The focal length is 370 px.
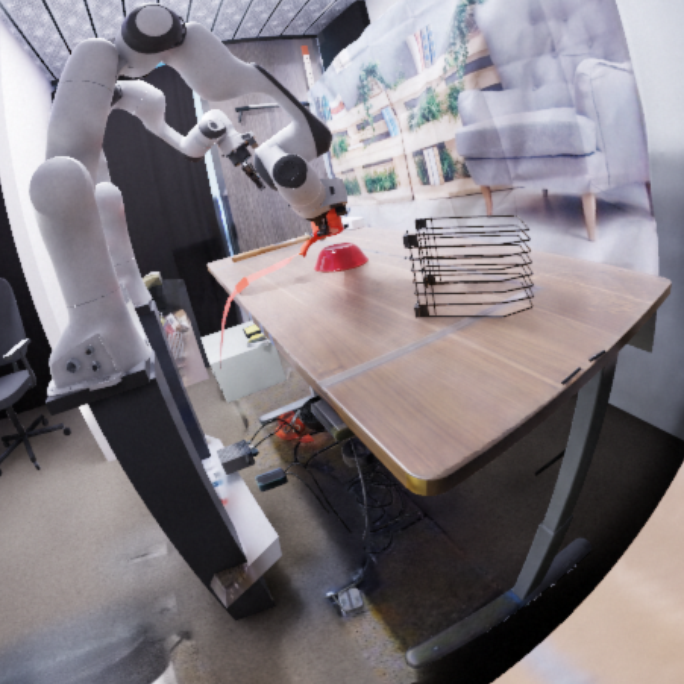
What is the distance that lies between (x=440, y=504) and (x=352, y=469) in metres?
0.411

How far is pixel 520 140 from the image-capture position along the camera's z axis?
0.805m

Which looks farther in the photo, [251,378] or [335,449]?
[251,378]

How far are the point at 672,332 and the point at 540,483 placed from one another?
31.99 inches

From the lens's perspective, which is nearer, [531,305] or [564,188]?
[531,305]

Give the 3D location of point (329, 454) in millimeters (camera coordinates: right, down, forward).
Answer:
(-49, 503, 1622)

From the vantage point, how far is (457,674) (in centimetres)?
68.6

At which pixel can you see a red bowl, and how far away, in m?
(332, 255), 1.015 m

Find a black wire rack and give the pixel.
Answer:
[422, 313]

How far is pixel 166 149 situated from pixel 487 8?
91.53 inches

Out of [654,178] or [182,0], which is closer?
[654,178]

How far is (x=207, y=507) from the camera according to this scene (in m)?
0.731

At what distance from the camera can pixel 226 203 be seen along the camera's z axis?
2574 millimetres

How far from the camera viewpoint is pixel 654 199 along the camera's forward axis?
1.004 m

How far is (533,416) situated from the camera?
0.363 meters

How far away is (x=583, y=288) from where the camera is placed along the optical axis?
62.6 cm

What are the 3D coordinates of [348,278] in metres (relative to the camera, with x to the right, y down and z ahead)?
(0.016, -0.162, 0.940)

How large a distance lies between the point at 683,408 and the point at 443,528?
1150 mm

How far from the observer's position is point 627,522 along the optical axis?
0.936 meters
